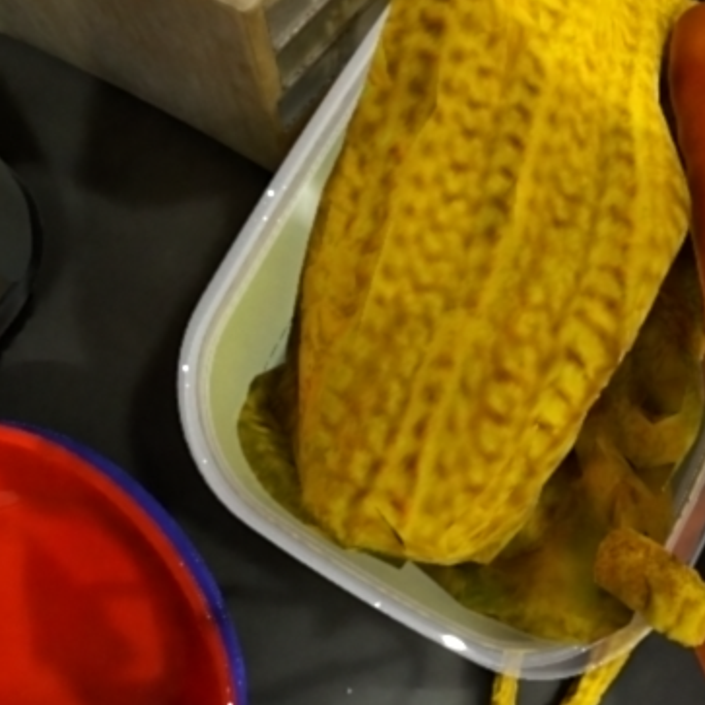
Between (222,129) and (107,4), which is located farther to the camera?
(222,129)

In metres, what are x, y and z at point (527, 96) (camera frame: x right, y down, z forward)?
(0.039, -0.054, 0.111)

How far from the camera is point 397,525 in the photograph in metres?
0.108

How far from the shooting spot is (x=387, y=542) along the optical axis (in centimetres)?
11.0

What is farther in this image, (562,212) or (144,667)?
(144,667)

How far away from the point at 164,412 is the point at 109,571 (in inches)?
2.09

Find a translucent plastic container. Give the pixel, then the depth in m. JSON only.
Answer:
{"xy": [239, 303], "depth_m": 0.122}

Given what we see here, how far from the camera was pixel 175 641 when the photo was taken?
151 millimetres

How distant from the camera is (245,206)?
18.4cm

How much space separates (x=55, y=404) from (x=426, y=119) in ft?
0.473

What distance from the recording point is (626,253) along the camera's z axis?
0.107 metres

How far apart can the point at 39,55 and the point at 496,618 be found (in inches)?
10.27

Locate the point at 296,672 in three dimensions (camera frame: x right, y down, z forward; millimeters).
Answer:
(-14, 99, 159)

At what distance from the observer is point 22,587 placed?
0.495 feet

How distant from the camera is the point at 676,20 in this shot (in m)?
0.123

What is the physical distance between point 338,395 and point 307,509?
0.084 feet

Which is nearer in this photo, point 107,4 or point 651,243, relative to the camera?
point 651,243

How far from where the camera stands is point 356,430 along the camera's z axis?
0.370 feet
